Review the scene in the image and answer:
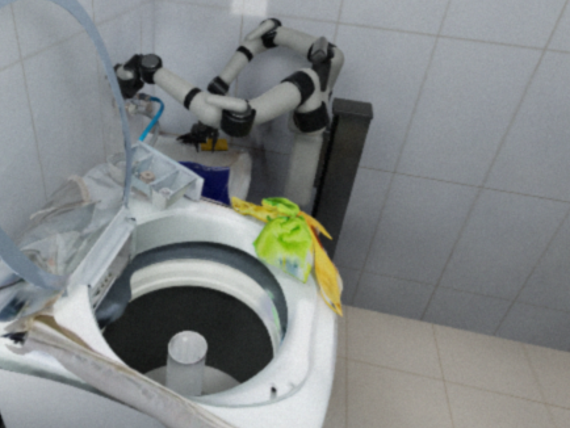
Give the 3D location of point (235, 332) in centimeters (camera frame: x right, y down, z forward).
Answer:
(-16.6, 39.0, 148.8)

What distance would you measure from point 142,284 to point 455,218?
1.417 metres

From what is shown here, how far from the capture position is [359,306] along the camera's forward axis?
2.454 metres

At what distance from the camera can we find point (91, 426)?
84.4 centimetres

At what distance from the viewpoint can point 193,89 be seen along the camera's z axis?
3.744ft

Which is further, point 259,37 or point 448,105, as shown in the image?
point 448,105

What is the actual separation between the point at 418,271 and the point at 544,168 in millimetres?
698

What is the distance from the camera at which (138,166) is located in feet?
3.985

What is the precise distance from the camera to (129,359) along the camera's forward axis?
1465mm

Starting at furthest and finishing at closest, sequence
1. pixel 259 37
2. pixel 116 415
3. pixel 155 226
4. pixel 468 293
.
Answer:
pixel 468 293 > pixel 259 37 > pixel 155 226 > pixel 116 415

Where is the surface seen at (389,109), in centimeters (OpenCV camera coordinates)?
(40.8, -41.7, 183.4)

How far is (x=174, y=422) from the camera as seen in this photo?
78.1 cm

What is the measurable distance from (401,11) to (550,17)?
1.581ft

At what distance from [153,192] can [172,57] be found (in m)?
0.876

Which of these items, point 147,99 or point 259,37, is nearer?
point 147,99

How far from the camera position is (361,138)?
4.875ft

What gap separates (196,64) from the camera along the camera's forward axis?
180.2 centimetres
